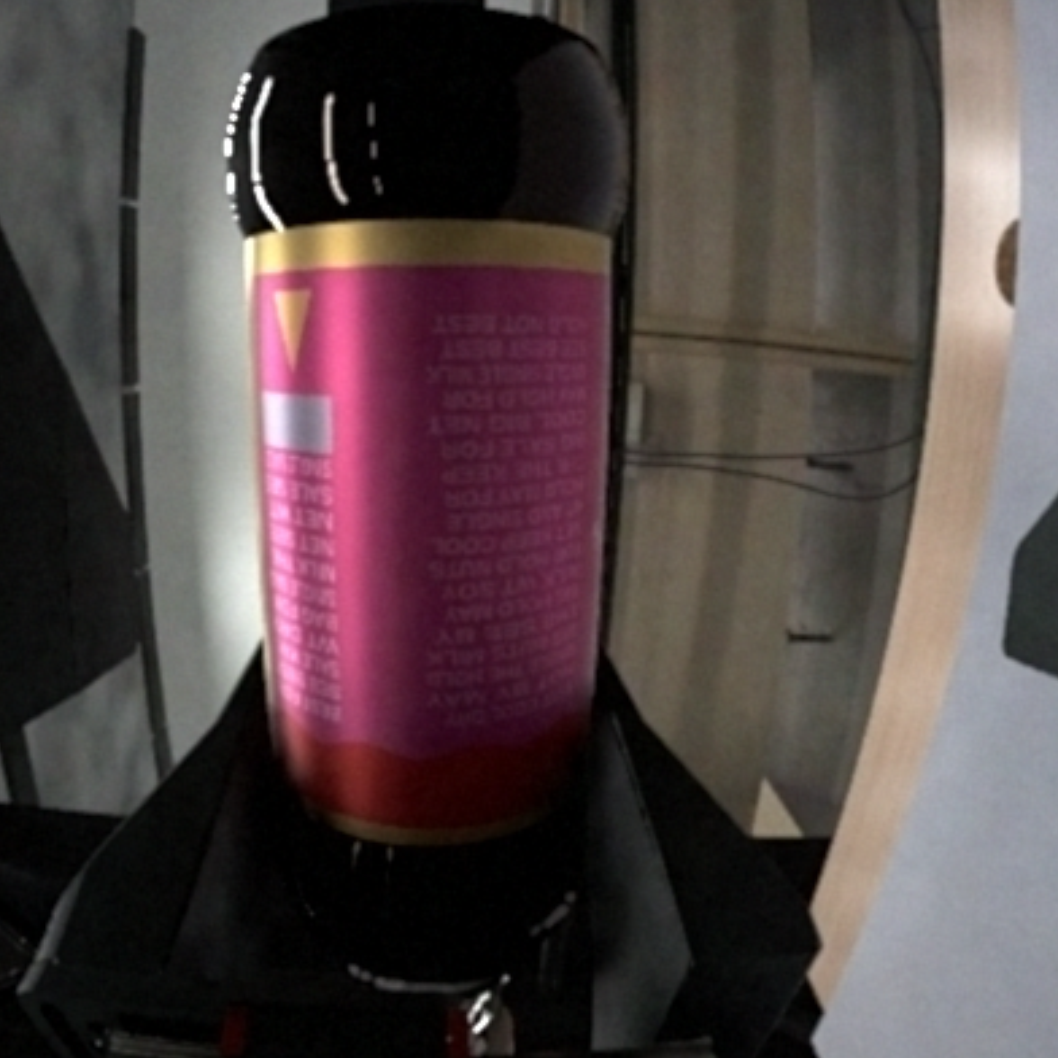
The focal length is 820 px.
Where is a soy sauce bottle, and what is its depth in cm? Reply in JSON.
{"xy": [425, 425], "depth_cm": 10.8}
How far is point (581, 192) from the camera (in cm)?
10.3
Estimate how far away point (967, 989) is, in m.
0.338
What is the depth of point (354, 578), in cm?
11.7
